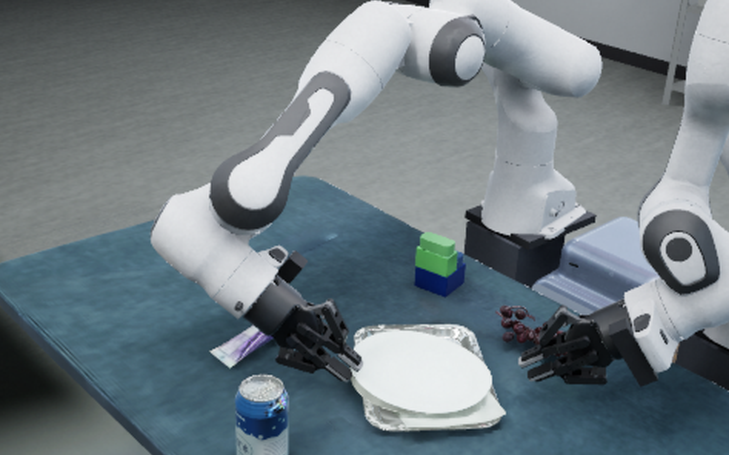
The camera sees the blue toy block @ (448,285) at a depth of 5.2 feet.
The distance separating the dark red grapes @ (528,334) and the white plate @ (412,378) is roughly 0.7 feet.
Relative to the camera, the dark red grapes @ (528,334) sits at a depth of 4.7 feet.
The camera is separated from the green toy block @ (432,254) by 5.2 feet.
The camera sees the white plate @ (412,378) at a depth of 4.5 feet.
The range from the camera to the point at (519,174) is 5.8 feet.
Measured from the camera, the point at (529,48) is 5.2 feet away.
